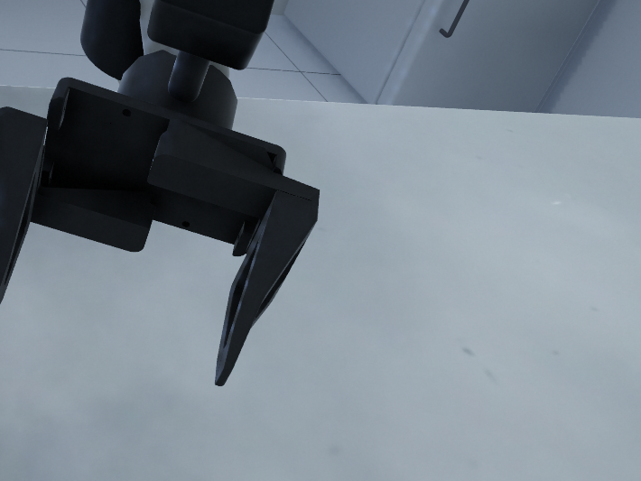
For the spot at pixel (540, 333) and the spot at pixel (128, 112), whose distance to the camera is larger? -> spot at pixel (540, 333)
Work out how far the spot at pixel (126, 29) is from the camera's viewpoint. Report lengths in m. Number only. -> 0.450
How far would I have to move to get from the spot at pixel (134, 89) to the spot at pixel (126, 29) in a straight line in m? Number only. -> 0.052
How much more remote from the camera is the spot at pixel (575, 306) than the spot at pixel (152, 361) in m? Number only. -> 0.219
